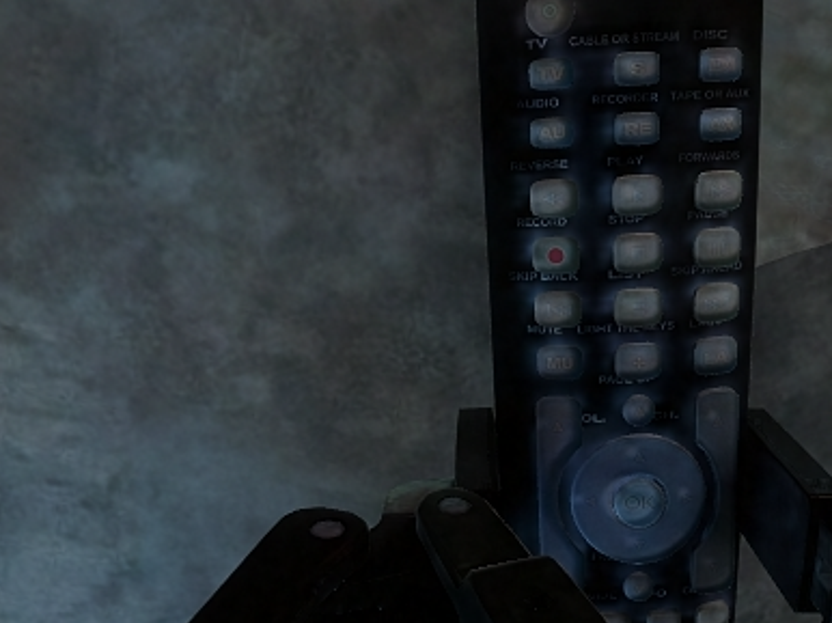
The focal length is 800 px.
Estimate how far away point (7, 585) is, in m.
0.213
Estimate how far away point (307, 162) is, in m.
0.179
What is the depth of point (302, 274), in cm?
18.7
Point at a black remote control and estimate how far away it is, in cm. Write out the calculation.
Pixel: (604, 438)
Opposite edges: (487, 269), (756, 269)
Size in the image = 756 - 487 = 269 px
Physical size ≈ 4.7 cm
Distance from the camera = focal length × physical size / size in the image = 800 × 4.7 / 269 = 14.0 cm
